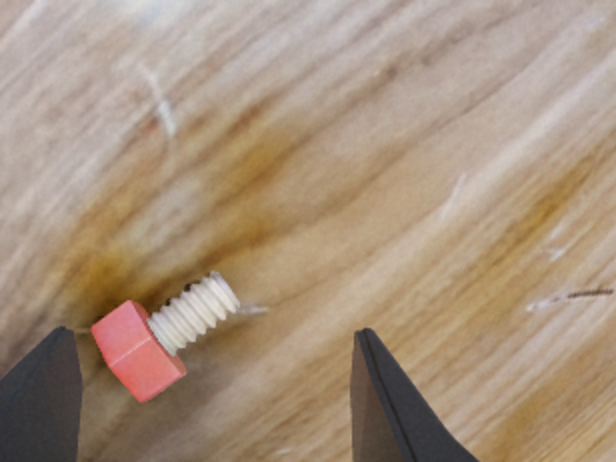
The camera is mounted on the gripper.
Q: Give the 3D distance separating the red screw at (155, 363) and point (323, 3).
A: ~9.1 cm
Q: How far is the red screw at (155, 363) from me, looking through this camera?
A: ~11.4 cm
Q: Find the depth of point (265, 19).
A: ~11.6 cm
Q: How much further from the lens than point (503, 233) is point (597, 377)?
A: ~3.1 cm
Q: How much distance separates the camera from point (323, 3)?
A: ~11.7 cm
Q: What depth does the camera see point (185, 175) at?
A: ~12.4 cm
